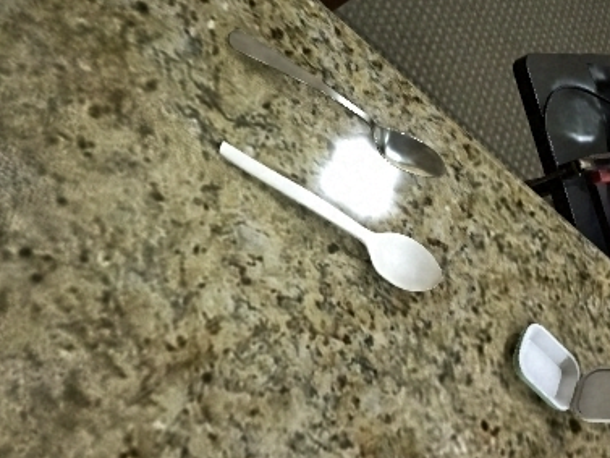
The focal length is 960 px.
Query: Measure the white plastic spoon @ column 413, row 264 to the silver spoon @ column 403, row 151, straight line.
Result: 8.2 centimetres.
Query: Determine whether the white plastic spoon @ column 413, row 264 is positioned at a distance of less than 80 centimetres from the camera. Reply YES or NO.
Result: YES.
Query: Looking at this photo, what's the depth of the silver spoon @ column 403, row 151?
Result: 65.9 centimetres.
